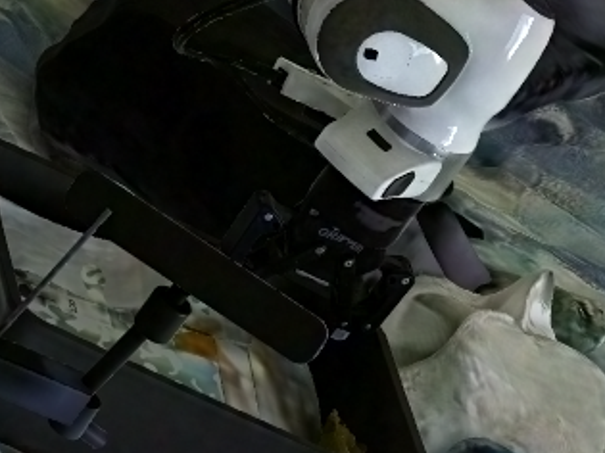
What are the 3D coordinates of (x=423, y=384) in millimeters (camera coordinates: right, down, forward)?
(93, 122, 3801)

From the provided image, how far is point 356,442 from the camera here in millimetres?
3619

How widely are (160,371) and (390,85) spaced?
0.863 feet

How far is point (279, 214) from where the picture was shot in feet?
11.902

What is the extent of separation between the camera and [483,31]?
3529mm

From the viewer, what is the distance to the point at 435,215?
158.48 inches

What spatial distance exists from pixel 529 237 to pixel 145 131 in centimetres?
52.7

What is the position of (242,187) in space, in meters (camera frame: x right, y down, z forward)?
(-0.046, -0.030, 3.782)

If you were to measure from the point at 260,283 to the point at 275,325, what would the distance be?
0.026 m

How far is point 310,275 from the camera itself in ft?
11.996

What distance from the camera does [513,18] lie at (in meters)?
3.529

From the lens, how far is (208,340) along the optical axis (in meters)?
3.585

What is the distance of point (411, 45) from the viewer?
3500mm

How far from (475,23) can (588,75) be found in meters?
1.028

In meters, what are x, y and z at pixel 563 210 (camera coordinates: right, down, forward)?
(0.228, -0.014, 4.298)

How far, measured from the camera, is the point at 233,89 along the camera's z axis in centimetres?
379.4

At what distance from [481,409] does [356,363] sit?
133mm

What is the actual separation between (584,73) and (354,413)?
0.921 metres
